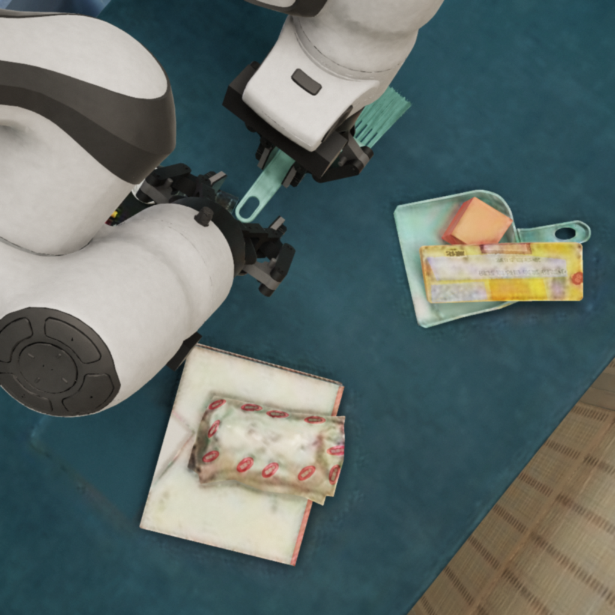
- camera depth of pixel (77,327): 40.2 centimeters
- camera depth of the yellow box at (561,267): 85.8 centimeters
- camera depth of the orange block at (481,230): 85.3 centimeters
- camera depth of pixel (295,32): 54.4 centimeters
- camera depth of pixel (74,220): 43.6 centimeters
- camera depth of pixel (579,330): 90.6 centimeters
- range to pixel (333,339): 88.7 centimeters
